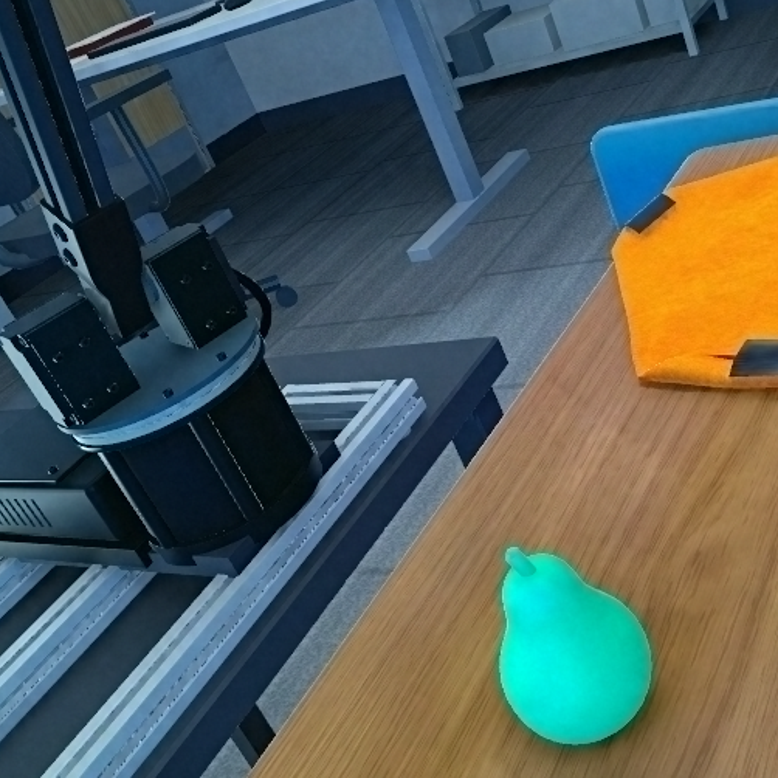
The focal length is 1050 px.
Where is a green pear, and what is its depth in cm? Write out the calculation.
Position in the image: (591, 664)
Opposite edges: (573, 743), (578, 575)
Size in the image = sqrt((578 - 573)**2 + (743 - 575)**2) = 168 px
Real size ~ 4.4 cm
Depth = focal length * real size / size in the image = 1050 * 4.4 / 168 = 27.5 cm
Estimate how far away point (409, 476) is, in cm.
56.2
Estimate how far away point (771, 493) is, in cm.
35.2
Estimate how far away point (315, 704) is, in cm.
34.0
